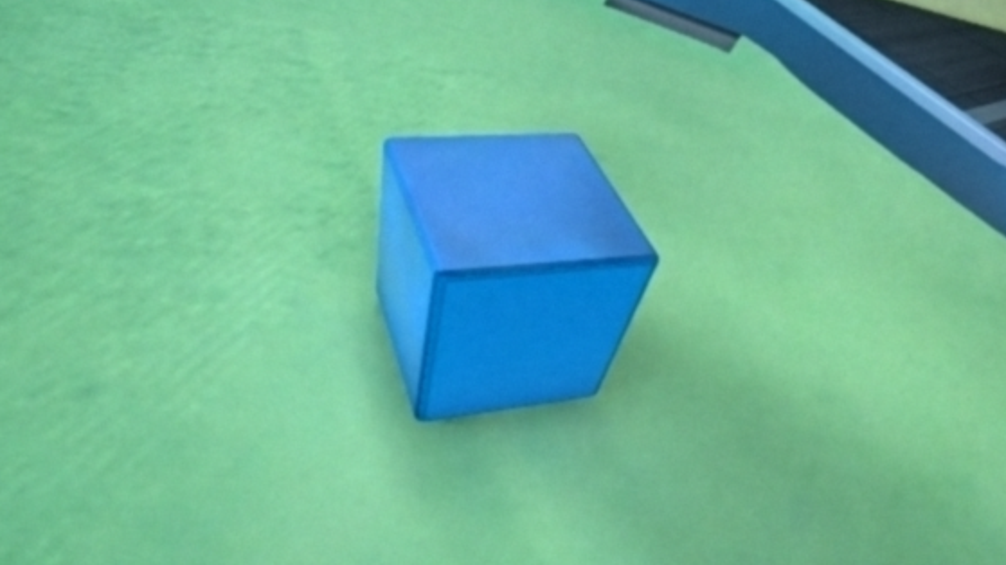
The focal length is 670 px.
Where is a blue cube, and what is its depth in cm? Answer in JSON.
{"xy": [551, 297], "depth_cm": 8.3}
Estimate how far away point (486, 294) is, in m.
0.079
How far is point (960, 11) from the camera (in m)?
0.066
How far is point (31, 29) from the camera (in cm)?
14.6
